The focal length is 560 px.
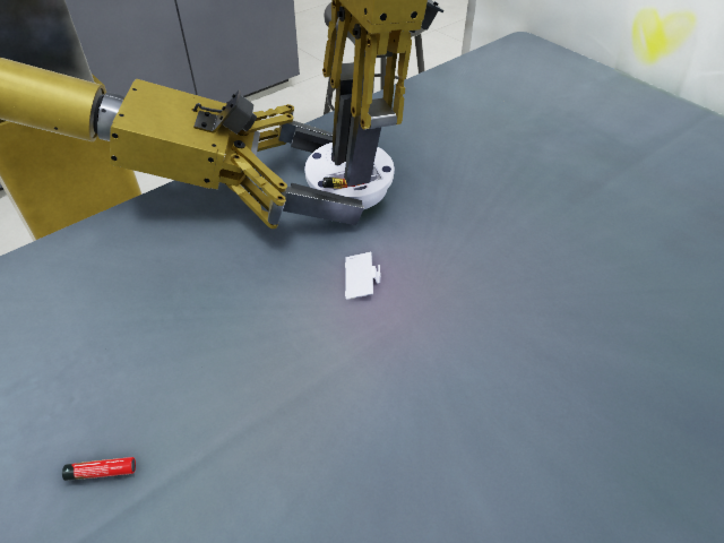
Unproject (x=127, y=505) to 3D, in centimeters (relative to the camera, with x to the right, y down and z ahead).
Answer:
(-14.7, 14.7, 34.6)

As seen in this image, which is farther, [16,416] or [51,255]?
[51,255]

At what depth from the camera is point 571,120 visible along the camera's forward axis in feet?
2.183

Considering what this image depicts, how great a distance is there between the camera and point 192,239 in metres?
0.519

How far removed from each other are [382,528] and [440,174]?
1.204 ft

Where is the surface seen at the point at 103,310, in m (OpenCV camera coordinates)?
(-0.214, 0.032, 0.457)

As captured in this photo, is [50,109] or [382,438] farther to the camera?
[50,109]

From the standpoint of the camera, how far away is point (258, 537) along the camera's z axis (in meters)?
0.334

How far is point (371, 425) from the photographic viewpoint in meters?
0.386

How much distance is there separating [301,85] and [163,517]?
2126mm

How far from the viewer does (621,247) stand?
0.513 m

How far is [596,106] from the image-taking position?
0.687m

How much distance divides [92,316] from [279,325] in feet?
0.511

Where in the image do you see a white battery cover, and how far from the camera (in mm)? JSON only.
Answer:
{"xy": [355, 275], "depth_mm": 481}

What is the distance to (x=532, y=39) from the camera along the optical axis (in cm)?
82.4

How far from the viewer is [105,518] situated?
0.340 metres

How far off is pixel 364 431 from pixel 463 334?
11.5cm

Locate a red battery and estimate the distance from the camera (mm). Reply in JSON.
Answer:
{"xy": [128, 466], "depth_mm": 354}

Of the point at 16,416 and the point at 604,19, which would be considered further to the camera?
the point at 604,19
